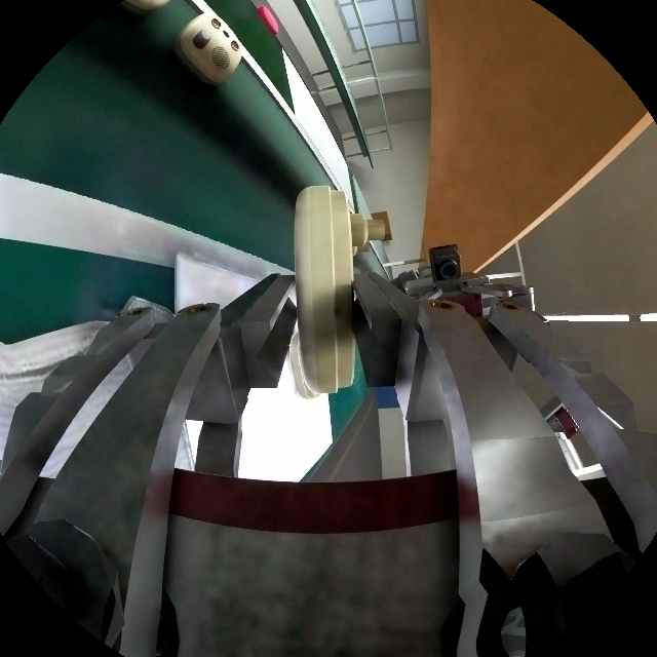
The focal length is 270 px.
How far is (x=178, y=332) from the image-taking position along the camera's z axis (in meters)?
0.040

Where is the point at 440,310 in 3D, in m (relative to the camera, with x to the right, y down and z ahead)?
(0.022, -0.004, 0.049)

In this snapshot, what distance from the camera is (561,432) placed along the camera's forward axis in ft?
1.387

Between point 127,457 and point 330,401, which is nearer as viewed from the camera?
point 127,457

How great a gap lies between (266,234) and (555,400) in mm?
718

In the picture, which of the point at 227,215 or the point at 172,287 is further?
the point at 227,215

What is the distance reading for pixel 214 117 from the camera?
24.5 centimetres

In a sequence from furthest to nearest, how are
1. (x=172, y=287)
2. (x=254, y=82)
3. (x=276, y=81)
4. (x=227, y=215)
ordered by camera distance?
(x=276, y=81) > (x=254, y=82) > (x=227, y=215) > (x=172, y=287)

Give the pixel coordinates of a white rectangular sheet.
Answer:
(319,129)

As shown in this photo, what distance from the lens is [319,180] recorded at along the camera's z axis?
2.251 ft

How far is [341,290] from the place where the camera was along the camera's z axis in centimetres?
10.2

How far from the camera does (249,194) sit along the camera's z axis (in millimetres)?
332

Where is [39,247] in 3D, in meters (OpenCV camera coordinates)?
(-0.161, -0.045, 0.080)

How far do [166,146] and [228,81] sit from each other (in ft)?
0.716

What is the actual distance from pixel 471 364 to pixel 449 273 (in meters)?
0.207

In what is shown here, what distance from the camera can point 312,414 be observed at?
0.427 meters

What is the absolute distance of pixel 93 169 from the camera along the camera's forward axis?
0.378ft

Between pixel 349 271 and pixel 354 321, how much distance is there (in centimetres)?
2.0
